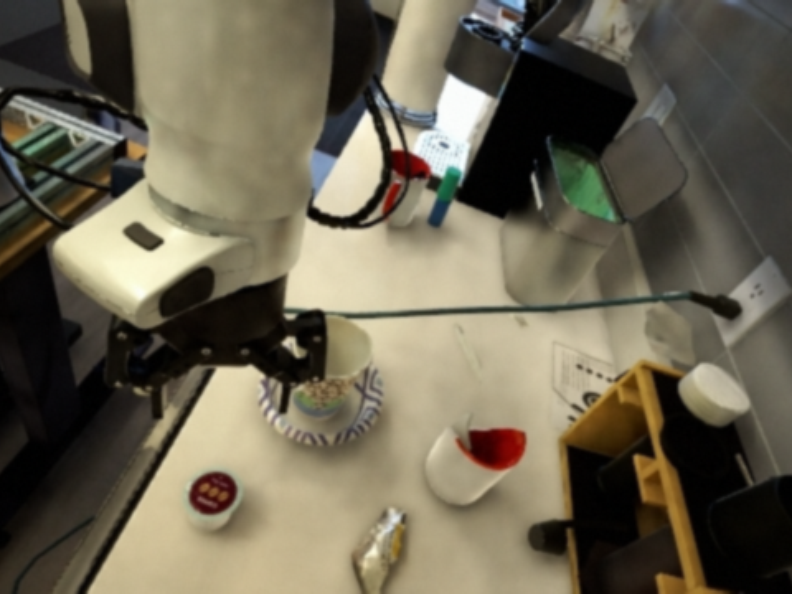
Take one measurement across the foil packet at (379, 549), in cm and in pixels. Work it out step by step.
Real size ≈ 4.1 cm
Opposite edges: (361, 541), (397, 558)
Apparent size = √((397 − 361)² + (558 − 541)²) = 40 px
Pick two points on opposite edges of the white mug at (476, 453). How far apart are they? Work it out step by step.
Real size ≈ 8.2 cm
Opposite edges: (476, 427), (476, 499)
Apparent size = 499 − 427 = 72 px
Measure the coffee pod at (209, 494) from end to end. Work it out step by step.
Real size ≈ 5.1 cm
Opposite edges: (192, 476), (229, 514)
Apparent size = √((229 − 192)² + (514 − 476)²) = 53 px
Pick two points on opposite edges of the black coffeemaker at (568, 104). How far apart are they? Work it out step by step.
Real size ≈ 31.4 cm
Opposite edges: (485, 112), (638, 99)
Apparent size = √((638 − 485)² + (112 − 99)²) = 154 px
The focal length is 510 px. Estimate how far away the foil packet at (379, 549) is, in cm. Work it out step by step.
Depth = focal length × real size / apparent size = 510 × 4.1 / 40 = 52.3 cm
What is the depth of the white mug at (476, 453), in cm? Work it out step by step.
Depth = focal length × real size / apparent size = 510 × 8.2 / 72 = 58.1 cm
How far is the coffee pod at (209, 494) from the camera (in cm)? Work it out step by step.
Depth = focal length × real size / apparent size = 510 × 5.1 / 53 = 49.1 cm
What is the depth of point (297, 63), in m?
0.231
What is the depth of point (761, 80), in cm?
81.0
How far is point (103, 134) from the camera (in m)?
0.958
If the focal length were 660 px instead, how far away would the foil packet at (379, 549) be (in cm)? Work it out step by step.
Depth = focal length × real size / apparent size = 660 × 4.1 / 40 = 67.6 cm
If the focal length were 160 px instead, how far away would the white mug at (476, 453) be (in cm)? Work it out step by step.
Depth = focal length × real size / apparent size = 160 × 8.2 / 72 = 18.2 cm
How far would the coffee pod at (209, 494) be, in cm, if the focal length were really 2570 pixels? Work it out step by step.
Depth = focal length × real size / apparent size = 2570 × 5.1 / 53 = 247.3 cm
